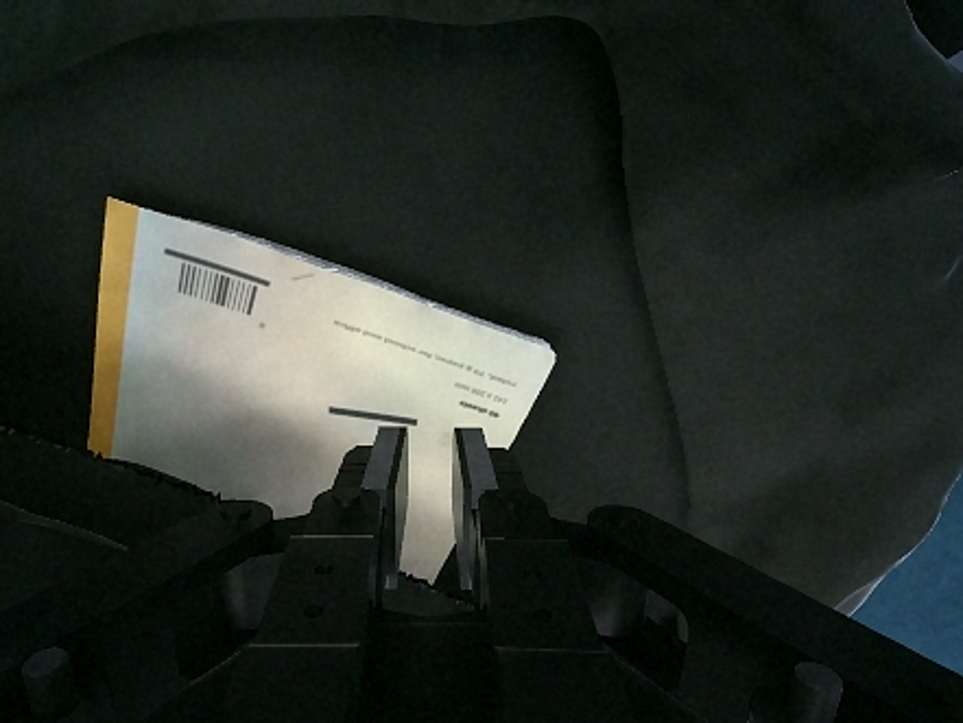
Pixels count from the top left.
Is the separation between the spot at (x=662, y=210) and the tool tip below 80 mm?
no

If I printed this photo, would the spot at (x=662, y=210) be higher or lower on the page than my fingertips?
higher

